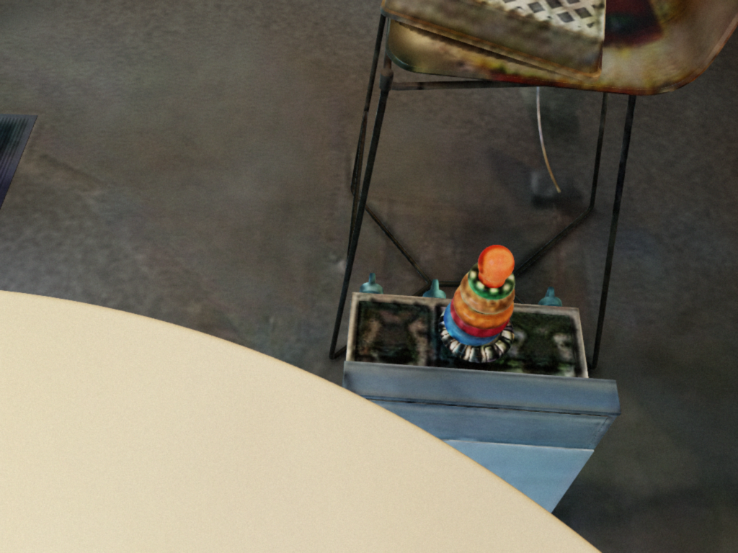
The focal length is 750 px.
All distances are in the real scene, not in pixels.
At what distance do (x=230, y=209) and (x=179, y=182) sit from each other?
0.156 meters

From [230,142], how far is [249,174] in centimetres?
12.9

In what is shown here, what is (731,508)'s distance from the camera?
1398 mm

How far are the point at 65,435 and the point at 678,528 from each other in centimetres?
133.4

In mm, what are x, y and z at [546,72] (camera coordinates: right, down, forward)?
(233, -268, 982)

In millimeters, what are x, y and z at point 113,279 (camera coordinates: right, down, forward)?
(-560, 7, 1643)

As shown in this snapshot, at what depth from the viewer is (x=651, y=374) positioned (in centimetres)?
156.7

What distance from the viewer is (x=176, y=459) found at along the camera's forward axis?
0.293m

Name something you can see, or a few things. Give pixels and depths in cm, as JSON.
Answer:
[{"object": "ring stacker", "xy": [483, 313], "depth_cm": 109.3}, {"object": "chair", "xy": [644, 38], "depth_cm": 105.5}]

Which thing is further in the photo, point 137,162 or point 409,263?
point 137,162

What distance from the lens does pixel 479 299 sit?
1.045 m

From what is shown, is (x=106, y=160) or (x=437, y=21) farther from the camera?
(x=106, y=160)

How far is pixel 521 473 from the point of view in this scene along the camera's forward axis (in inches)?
44.86

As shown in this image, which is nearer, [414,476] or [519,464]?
[414,476]

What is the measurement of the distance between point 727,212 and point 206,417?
1844mm

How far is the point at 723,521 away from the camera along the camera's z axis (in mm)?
1382

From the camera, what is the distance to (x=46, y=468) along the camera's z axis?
0.289 meters

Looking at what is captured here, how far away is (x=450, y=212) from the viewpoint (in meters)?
1.815
